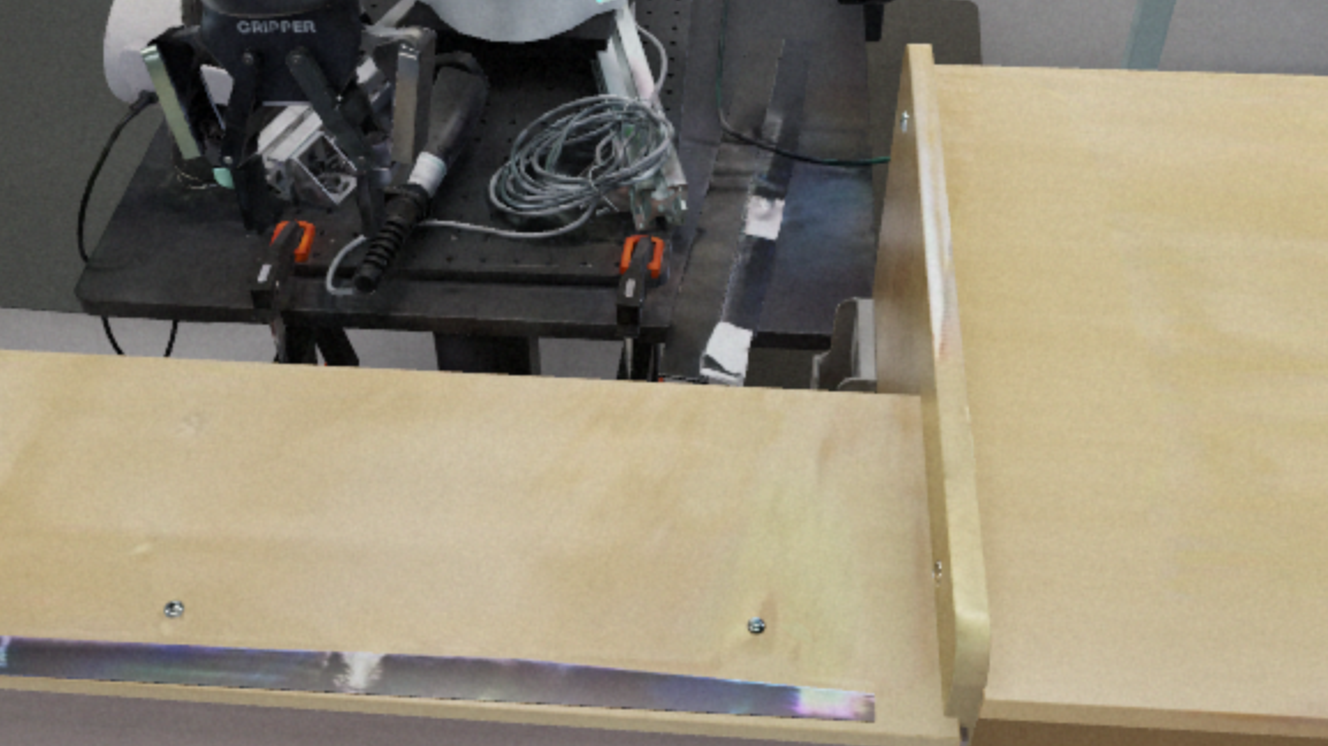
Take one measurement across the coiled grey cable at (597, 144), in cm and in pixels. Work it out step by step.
Physical size ≈ 14.9 cm
Opposite edges: (488, 188), (665, 118)
Apparent size = √((665 − 488)² + (188 − 118)²) = 190 px
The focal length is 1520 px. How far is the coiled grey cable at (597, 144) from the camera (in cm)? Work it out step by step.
Depth = focal length × physical size / apparent size = 1520 × 14.9 / 190 = 119.2 cm
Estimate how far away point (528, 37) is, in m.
1.245
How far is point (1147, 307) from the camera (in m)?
0.657
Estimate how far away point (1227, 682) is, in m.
0.522
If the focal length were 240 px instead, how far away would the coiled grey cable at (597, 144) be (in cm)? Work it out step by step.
Depth = focal length × physical size / apparent size = 240 × 14.9 / 190 = 18.8 cm
